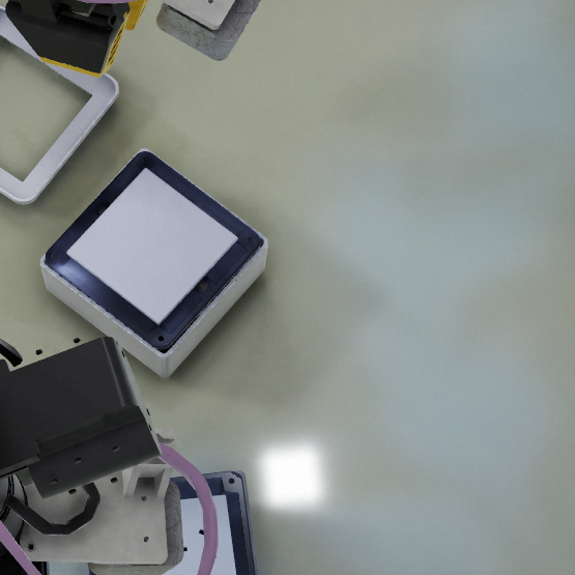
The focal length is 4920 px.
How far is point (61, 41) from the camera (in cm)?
250.2
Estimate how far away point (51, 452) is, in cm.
222.5
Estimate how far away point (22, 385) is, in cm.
221.8
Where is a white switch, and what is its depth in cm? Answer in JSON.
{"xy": [123, 260], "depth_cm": 253.4}
